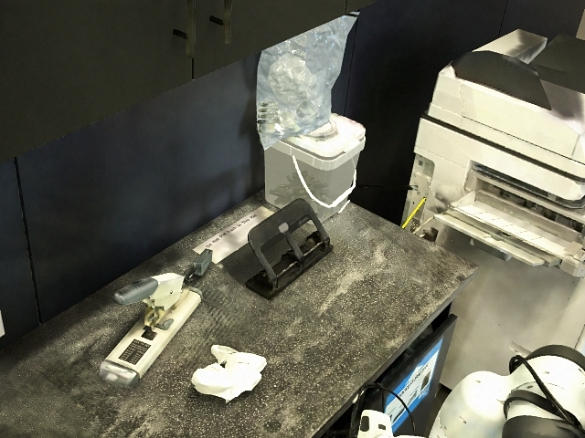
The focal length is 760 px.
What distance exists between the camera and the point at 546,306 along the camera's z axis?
228.6 centimetres

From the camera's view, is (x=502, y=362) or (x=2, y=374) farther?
(x=502, y=362)

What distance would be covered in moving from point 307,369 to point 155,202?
1.772 feet

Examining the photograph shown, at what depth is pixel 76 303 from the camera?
1.73 m

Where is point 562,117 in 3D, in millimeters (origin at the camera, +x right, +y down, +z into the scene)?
(717, -271, 2008)

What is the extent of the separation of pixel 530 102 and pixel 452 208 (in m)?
0.36

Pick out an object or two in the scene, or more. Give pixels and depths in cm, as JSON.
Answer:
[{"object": "heavy duty stapler", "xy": [167, 292], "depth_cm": 162.5}, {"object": "white tissue", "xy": [202, 381], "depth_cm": 147.5}, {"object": "printer tray", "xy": [461, 226], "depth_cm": 198.9}, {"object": "black hole punch", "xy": [301, 213], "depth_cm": 189.4}]

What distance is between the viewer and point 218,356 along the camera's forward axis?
1627 millimetres

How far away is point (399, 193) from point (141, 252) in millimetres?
1442

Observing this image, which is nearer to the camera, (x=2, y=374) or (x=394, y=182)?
(x=2, y=374)

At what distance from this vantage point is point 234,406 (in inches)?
60.11

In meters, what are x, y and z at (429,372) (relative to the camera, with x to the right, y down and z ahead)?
(0.373, 0.421, 2.066)

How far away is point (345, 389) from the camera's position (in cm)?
158.8

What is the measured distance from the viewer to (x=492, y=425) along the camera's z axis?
1.17m

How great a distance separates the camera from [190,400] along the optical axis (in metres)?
1.53

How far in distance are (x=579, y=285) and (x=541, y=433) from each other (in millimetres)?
1227

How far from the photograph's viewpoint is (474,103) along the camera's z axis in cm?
214.2

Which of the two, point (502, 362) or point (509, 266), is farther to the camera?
point (502, 362)
